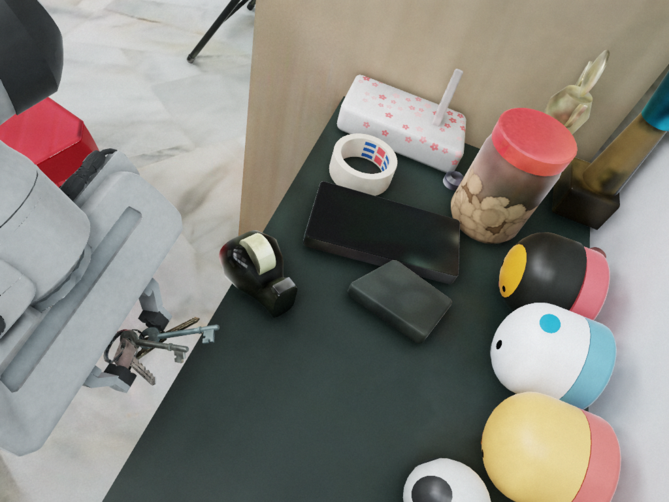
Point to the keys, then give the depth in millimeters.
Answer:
(127, 342), 400 millimeters

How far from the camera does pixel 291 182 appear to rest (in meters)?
1.04

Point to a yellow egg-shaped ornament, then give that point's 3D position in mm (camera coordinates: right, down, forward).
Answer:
(555, 455), at (190, 176, 427)

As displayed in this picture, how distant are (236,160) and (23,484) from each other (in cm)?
95.8

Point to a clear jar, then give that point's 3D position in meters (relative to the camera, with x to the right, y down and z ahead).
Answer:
(515, 191), at (0.222, -0.073, 0.612)

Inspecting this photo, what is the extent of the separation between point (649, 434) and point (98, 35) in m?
1.92

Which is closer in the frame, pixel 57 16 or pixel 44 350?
pixel 44 350

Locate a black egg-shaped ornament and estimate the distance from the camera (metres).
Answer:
[563, 273], 0.554 metres

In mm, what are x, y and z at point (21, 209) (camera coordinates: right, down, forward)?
(-169, -22, 269)

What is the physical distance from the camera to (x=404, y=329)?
57.5 centimetres

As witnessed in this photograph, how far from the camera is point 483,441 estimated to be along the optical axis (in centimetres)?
48.5

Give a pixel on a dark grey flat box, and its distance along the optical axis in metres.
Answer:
(393, 302), 0.580 metres

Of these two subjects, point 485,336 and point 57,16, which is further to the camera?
point 57,16

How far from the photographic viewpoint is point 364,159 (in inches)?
29.73

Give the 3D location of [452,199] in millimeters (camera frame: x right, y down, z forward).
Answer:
(170, -75, 716)

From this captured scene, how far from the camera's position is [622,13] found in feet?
2.06

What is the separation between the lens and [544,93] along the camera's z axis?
732 mm

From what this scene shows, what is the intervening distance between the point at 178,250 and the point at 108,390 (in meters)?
0.38

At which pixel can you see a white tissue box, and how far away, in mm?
(432,128), 753 mm

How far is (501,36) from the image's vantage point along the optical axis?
0.69 metres

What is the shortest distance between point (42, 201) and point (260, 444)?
0.31 metres

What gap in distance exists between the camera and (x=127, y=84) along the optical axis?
1.61 metres

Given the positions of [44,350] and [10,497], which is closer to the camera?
[44,350]
